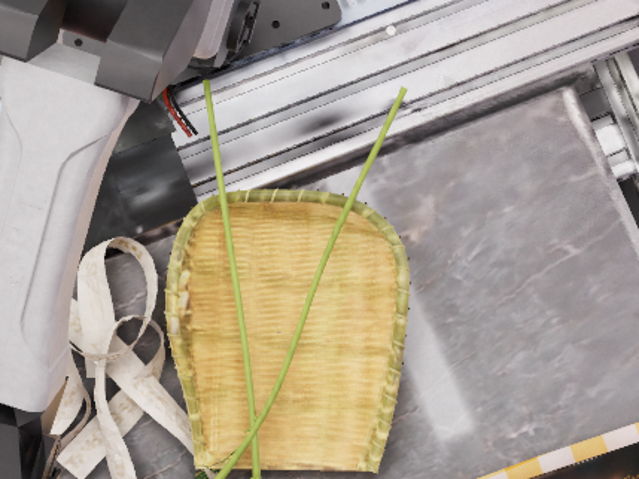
Please estimate how far the white ribbon at [142, 384] lies from pixel [279, 70]. [m] -> Measured in 3D, the distance from the white ribbon at [142, 384] to pixel [279, 70] is 0.26m.
Please estimate how far pixel [554, 386] lies from pixel [64, 26]. [m] -> Measured in 3D, the distance from pixel [554, 386] to pixel [64, 26] is 0.52m.
Please estimate how far pixel [480, 387] lies from pixel [273, 268]. [m] -> Measured in 3D, the distance from pixel [480, 387] to pixel [273, 268] is 0.18m.
